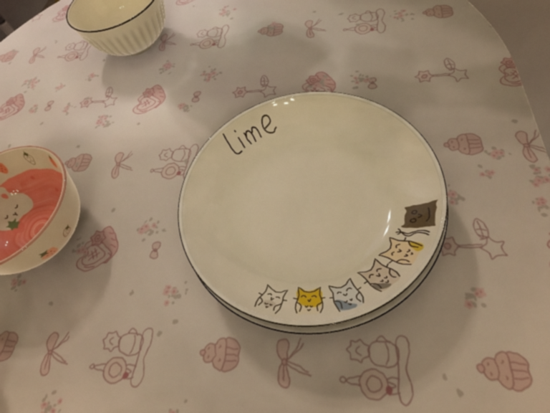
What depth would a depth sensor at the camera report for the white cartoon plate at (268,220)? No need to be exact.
Around 0.30 meters.
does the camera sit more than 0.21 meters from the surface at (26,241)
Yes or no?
Yes.
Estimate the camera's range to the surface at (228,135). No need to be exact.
Around 0.33 meters.
